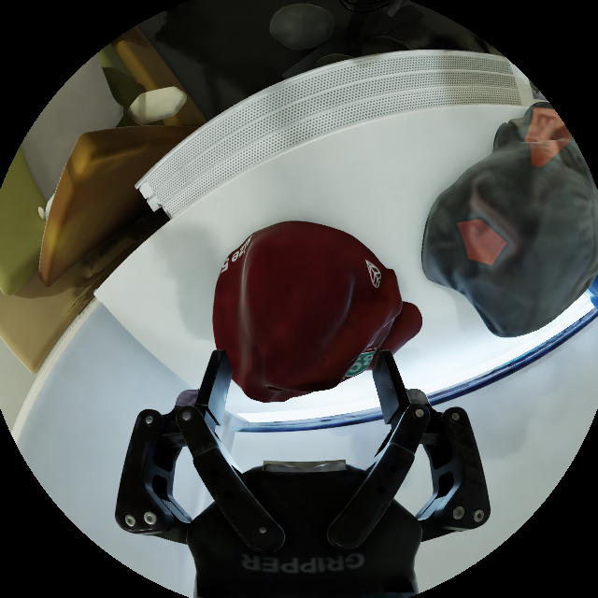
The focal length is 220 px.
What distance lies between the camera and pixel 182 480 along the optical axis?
0.282 meters

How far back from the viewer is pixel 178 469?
290 millimetres

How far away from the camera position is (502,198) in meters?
0.089

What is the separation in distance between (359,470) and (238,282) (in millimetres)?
163

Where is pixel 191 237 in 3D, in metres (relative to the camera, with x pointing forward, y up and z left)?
(0.196, 0.061, 0.108)

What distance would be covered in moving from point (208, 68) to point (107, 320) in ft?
3.347

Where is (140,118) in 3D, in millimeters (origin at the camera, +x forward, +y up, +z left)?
(317, 464, 406)

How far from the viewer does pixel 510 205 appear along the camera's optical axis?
3.34 inches

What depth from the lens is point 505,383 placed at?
262 mm

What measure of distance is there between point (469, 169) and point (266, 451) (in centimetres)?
55.8

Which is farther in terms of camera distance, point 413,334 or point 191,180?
point 191,180

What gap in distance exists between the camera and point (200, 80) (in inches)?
20.68

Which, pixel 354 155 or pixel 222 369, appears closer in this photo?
pixel 222 369

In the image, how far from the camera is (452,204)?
13.7 centimetres

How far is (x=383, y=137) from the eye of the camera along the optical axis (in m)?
0.130

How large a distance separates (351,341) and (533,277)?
0.530ft
